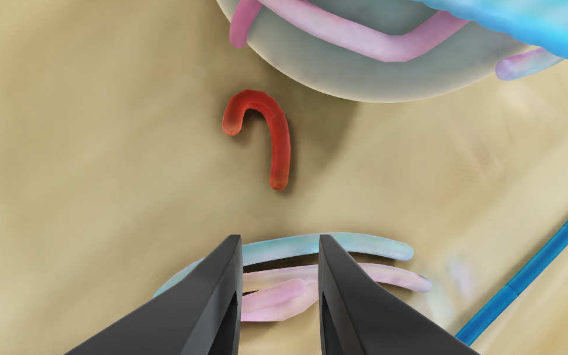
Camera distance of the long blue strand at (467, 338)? Depth: 18.0 centimetres.
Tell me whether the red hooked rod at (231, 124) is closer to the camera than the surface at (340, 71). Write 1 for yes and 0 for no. 0
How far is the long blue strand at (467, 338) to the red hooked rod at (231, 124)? approx 11.6 centimetres
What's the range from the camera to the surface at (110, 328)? It's roughly 7.2 centimetres from the lens.
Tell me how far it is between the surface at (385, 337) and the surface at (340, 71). Close to 5.9 centimetres.
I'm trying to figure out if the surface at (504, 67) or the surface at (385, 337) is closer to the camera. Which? The surface at (385, 337), by the look of it.
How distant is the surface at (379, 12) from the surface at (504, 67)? approx 2.9 centimetres
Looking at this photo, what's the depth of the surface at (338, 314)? About 8.8 centimetres from the camera.
